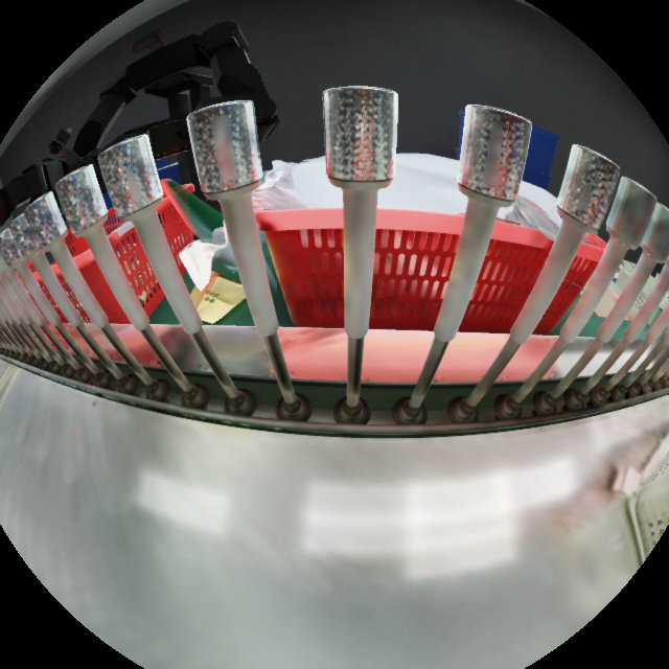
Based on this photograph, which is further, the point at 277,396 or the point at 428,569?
the point at 277,396

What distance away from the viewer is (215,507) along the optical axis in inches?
6.03

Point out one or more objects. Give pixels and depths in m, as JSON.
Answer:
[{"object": "peg", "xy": [363, 261], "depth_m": 0.107}, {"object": "silver cap", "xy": [585, 203], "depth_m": 0.065}]

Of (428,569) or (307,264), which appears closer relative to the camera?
(428,569)

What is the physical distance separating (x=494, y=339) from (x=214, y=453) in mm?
306

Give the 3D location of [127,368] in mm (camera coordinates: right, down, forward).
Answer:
(-246, 40, 245)

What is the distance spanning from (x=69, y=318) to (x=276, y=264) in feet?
0.765

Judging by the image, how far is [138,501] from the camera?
5.75 inches

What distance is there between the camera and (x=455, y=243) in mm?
250

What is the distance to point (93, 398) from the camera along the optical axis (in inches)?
8.32

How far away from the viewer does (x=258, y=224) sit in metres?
0.231

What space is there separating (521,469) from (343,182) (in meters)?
0.235

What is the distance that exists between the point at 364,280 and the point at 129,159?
118mm

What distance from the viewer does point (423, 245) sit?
0.848 ft

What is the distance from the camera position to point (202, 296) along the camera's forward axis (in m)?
0.433

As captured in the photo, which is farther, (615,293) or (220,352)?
(615,293)

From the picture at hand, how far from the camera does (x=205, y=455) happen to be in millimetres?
182

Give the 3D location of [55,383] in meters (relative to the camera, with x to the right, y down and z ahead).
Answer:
(-0.396, 0.069, 0.222)
